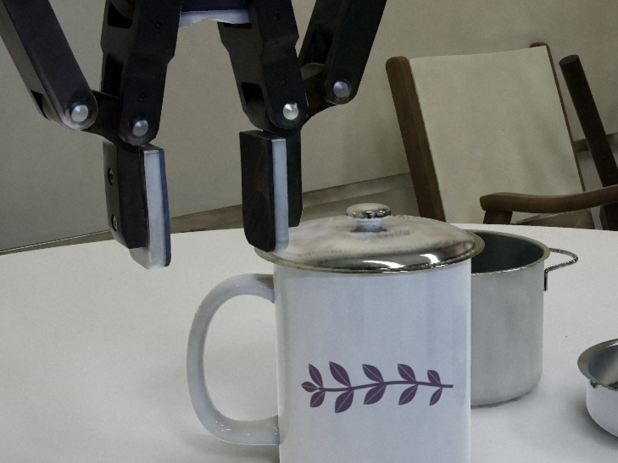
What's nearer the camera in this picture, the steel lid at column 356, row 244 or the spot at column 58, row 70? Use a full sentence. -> Between the spot at column 58, row 70 and the steel lid at column 356, row 244, the nearer to the camera turns out to be the spot at column 58, row 70.
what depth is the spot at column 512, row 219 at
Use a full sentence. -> The photo places the spot at column 512, row 219 at a depth of 2.2 meters.
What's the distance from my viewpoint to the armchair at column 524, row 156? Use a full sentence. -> The estimated depth of the armchair at column 524, row 156 from the camera is 2.2 meters.
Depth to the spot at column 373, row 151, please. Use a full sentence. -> The camera is separated from the spot at column 373, row 151 by 2.1 meters.
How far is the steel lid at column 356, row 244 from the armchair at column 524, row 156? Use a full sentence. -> Measured point to point, the steel lid at column 356, row 244 and the armchair at column 524, row 156 are 1.8 meters apart.
